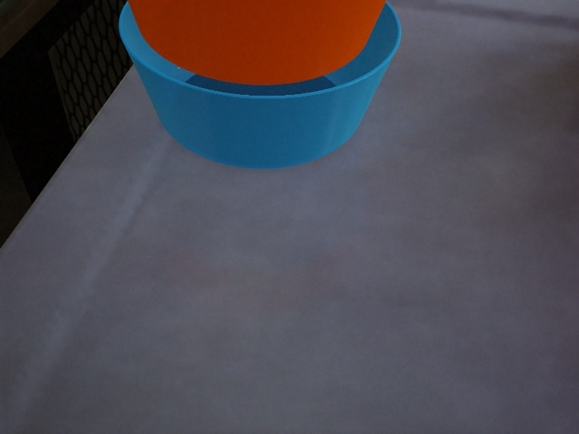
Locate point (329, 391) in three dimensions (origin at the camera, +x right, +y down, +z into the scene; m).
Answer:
(0.013, 0.056, 0.180)

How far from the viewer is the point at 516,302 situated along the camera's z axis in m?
0.21

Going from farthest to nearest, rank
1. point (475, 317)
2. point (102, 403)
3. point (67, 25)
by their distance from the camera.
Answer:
point (67, 25) > point (475, 317) > point (102, 403)

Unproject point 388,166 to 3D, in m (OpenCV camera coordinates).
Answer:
(0.045, -0.023, 0.256)

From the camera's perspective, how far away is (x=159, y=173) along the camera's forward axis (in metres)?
0.24

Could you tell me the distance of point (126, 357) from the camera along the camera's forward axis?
185 millimetres

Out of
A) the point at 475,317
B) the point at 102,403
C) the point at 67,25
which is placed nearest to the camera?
the point at 102,403

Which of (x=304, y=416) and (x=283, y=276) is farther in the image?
(x=283, y=276)

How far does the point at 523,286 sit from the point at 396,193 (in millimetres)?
64

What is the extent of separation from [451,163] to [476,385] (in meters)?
0.11

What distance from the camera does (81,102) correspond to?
140.2 centimetres

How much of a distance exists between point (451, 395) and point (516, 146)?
13.9cm

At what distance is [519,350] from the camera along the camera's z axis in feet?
0.63

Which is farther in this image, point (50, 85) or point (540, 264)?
point (50, 85)

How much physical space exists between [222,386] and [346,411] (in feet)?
0.13

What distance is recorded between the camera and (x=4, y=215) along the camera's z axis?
144.1cm

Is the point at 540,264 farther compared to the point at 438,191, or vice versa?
the point at 438,191

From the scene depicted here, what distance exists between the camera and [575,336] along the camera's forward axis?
0.20 meters

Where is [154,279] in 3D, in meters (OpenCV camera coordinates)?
(-0.049, 0.023, 0.206)

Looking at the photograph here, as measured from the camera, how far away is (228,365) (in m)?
0.18

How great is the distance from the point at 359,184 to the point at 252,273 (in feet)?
0.22

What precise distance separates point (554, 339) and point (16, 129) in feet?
2.68

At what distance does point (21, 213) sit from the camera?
144.7 centimetres
